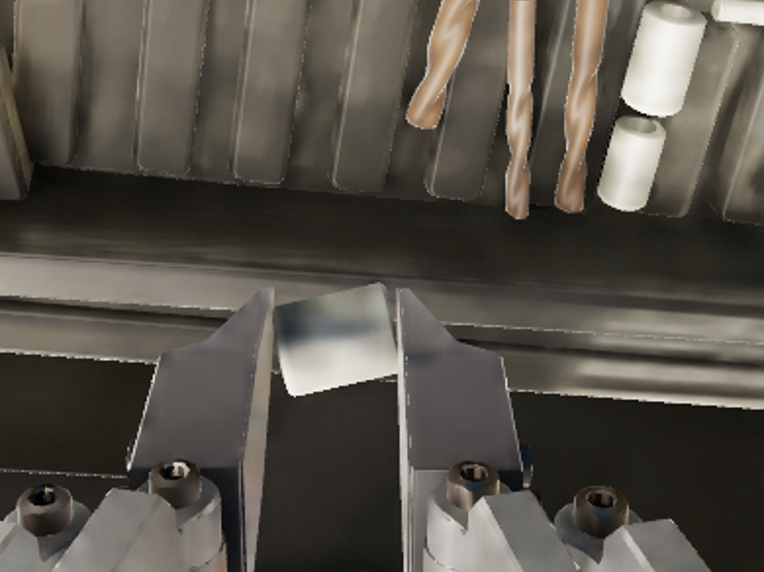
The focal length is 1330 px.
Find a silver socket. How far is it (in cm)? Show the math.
Location: (365, 332)
Endpoints: (278, 352), (393, 326)
Span in pixels = √((393 − 278)² + (352 − 326)²) = 118 px
Physical span ≈ 1.7 cm
Distance from the camera = focal length × physical span ÷ span in pixels = 1330 × 1.7 ÷ 118 = 19.2 cm
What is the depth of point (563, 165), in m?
0.254
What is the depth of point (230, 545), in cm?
14.9
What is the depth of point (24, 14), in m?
0.228
